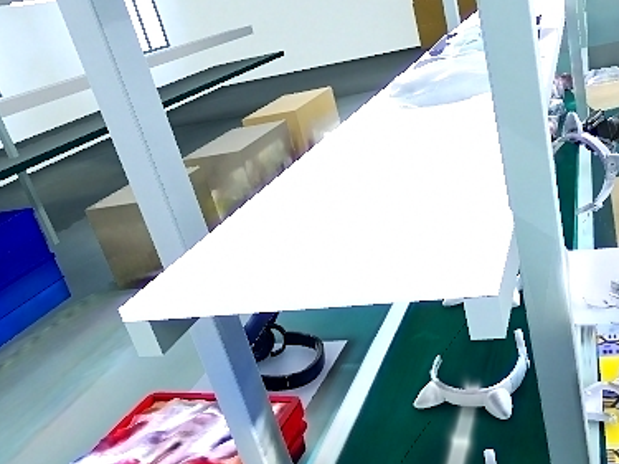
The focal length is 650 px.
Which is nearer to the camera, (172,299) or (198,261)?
(172,299)

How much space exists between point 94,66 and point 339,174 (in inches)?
11.32

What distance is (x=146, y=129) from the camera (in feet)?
2.15

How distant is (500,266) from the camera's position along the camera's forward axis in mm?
461

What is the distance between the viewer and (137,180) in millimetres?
673

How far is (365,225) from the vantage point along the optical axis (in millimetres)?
600

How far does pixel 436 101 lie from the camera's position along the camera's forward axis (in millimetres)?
1011

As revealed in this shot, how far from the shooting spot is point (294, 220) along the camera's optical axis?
0.67m

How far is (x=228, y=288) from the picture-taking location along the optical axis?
1.799 ft

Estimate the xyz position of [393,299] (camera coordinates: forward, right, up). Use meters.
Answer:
(0.470, 0.061, -0.049)

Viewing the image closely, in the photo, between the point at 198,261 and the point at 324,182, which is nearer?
the point at 198,261

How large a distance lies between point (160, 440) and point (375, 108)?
0.63 meters

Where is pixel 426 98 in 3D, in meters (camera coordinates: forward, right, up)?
(1.013, 0.183, 0.207)

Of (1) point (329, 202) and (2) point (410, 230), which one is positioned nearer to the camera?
(2) point (410, 230)

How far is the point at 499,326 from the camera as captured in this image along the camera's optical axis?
448mm

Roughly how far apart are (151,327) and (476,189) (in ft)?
1.04

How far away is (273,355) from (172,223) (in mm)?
666
